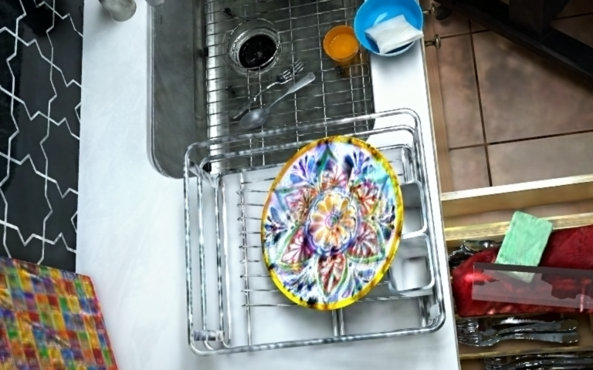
[request] Distance from the red cloth at (461, 289) to the translucent strip at (491, 284)?
[A] 0.04 m [B] 0.08 m [C] 0.06 m [D] 0.03 m
[reply] [C] 0.06 m
[request] quick check: the metal dish rack at (438, 314) or the red cloth at (461, 289) closer to cam?
[A] the red cloth [B] the metal dish rack
[reply] [B] the metal dish rack
[request] How far does the point at (211, 147) lie from the point of view of this shot?
[A] 0.74 m [B] 1.65 m [C] 1.10 m
[reply] [B] 1.65 m
[request] What's the distance from my viewpoint to the fork at (483, 329)?
[A] 1.35 m [B] 2.41 m
[reply] [A] 1.35 m
[request] Tell me the distance between the camera and the translucent strip at (491, 284).
[A] 1.91 m [B] 4.24 m [C] 1.28 m [D] 2.85 m
[reply] [C] 1.28 m
